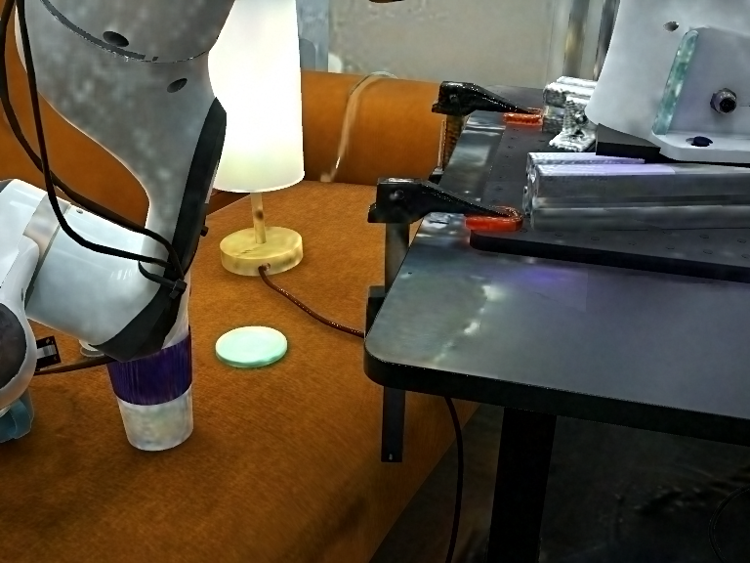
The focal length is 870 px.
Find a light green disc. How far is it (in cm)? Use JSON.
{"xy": [244, 346], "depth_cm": 103.0}
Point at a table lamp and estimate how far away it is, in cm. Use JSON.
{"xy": [250, 241], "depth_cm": 125.8}
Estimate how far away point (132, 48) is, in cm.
46.5
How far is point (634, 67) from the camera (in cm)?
64.2
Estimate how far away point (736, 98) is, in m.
0.62
